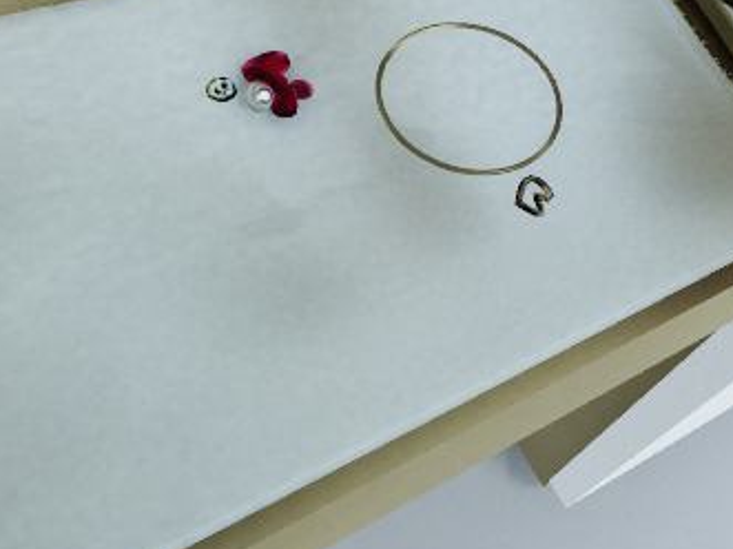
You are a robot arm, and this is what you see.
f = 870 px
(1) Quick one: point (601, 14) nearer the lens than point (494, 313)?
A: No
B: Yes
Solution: A
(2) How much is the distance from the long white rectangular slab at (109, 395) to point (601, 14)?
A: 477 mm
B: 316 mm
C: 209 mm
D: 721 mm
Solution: C
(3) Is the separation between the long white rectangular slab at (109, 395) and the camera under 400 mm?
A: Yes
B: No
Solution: A
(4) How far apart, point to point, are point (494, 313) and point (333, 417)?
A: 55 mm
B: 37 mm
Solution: A
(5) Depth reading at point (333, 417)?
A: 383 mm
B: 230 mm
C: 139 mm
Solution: B
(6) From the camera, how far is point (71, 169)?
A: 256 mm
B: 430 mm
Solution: A
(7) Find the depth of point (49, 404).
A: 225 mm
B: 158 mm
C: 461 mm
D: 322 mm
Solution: A
